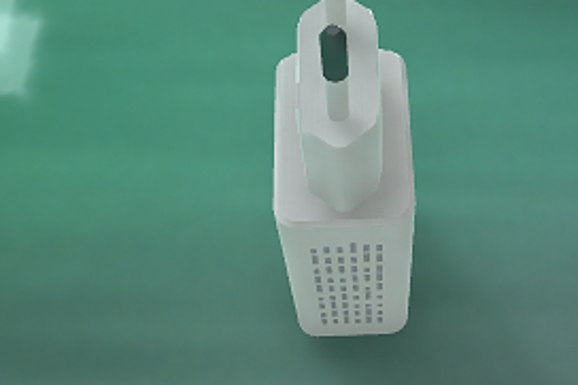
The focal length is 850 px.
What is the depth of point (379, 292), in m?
0.171
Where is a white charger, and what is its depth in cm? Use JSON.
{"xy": [338, 109], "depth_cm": 13.0}
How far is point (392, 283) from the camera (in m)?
0.167
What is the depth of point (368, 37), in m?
0.141
